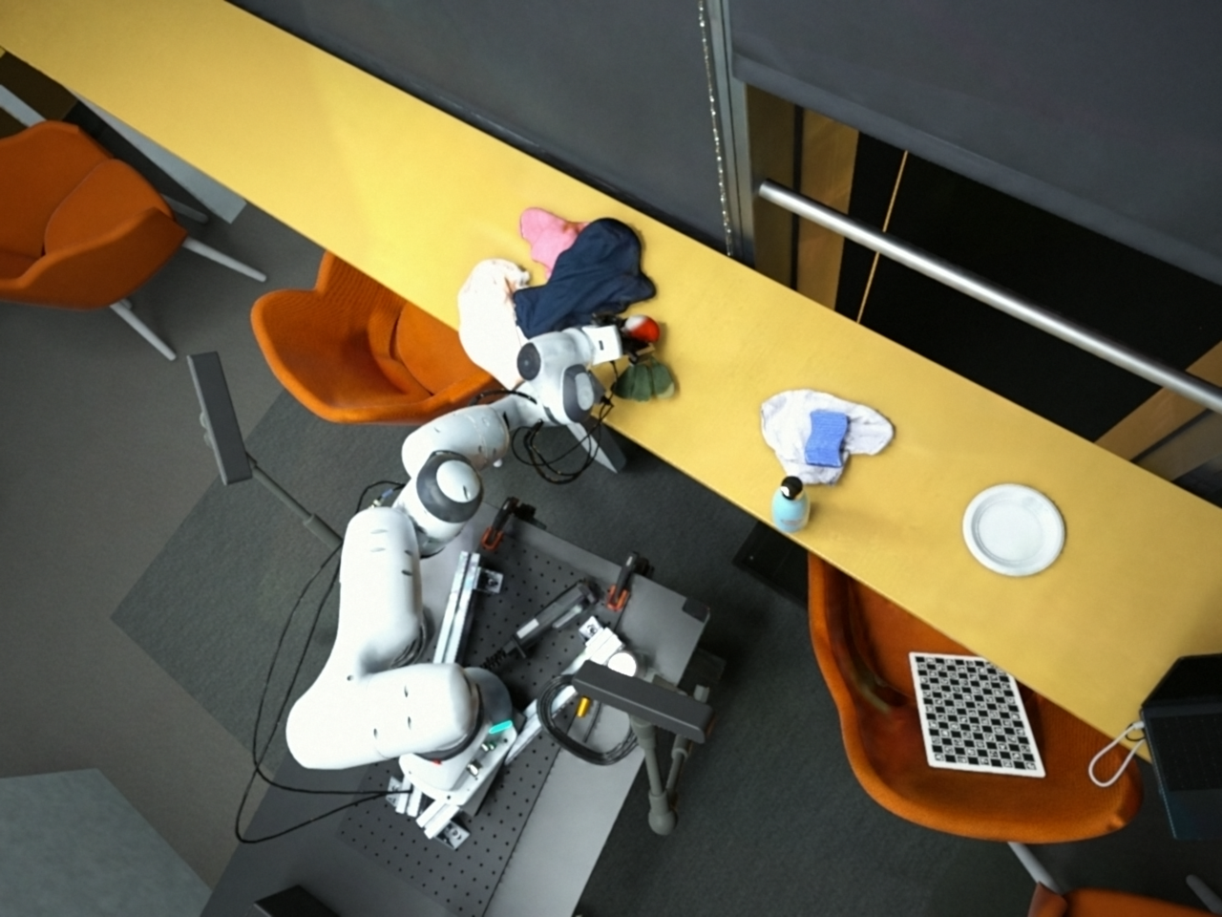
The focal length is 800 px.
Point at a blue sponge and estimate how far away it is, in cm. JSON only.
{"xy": [822, 425], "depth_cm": 158.8}
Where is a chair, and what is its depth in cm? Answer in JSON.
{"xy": [94, 225], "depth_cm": 259.1}
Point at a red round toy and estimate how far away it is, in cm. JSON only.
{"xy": [634, 384], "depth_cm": 170.1}
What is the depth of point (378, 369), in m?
2.157
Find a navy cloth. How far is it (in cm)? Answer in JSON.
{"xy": [596, 259], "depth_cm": 177.3}
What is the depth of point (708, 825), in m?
2.155
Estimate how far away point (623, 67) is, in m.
1.469
